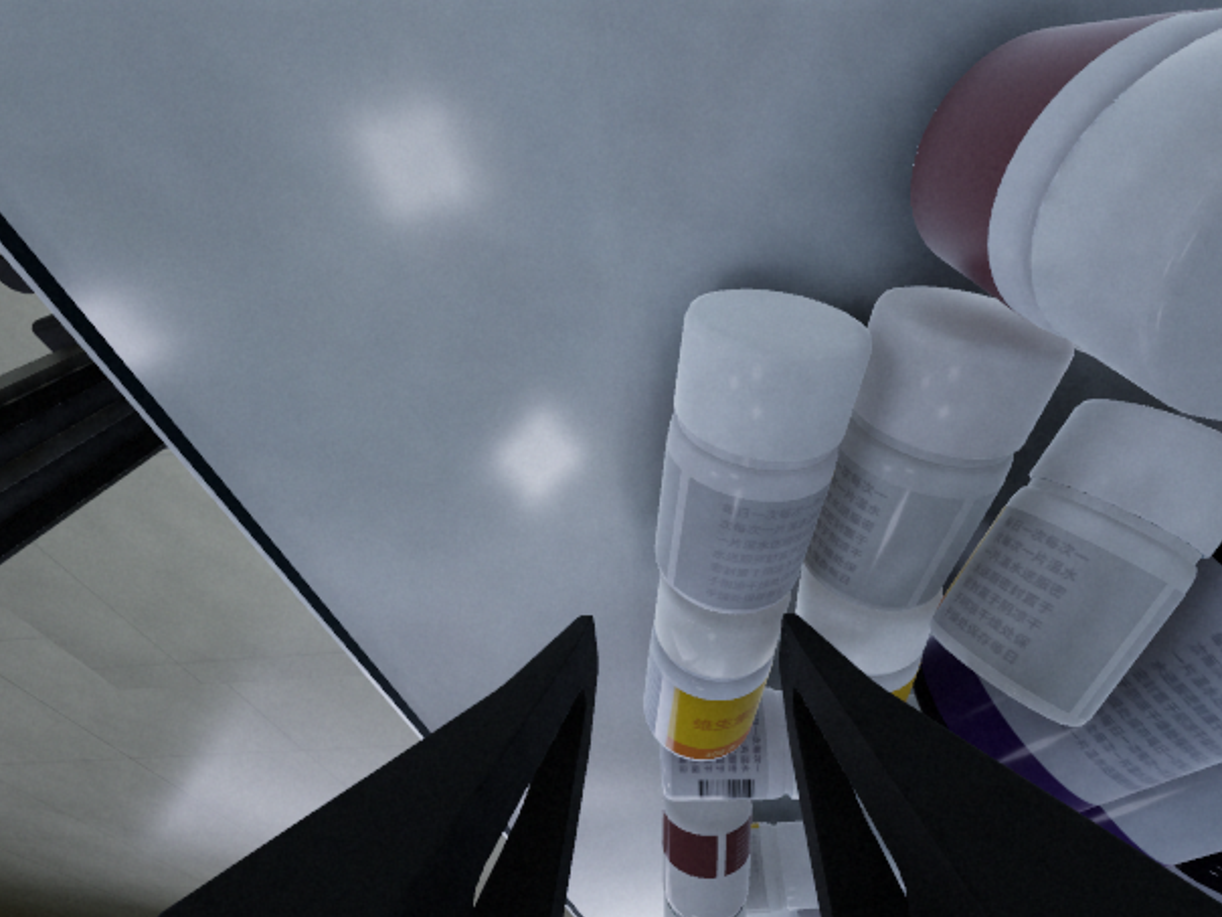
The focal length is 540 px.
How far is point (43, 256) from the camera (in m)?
0.092
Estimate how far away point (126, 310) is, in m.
0.097
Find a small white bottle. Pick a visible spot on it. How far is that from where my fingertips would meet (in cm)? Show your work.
Where the fingertips would meet: at (688, 638), depth ≈ 11.6 cm
Small white bottle: at (1061, 616), depth ≈ 8.9 cm
Forward = object depth - fingertip depth = 8.9 - 11.6 = -2.7 cm
Right of the fingertips ≈ 6.2 cm
Down from the fingertips ≈ -1.1 cm
Distance = √(forward² + right² + down²) = √((-2.7)² + 6.2² + (-1.1)²) = 6.9 cm
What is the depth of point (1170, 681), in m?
0.099
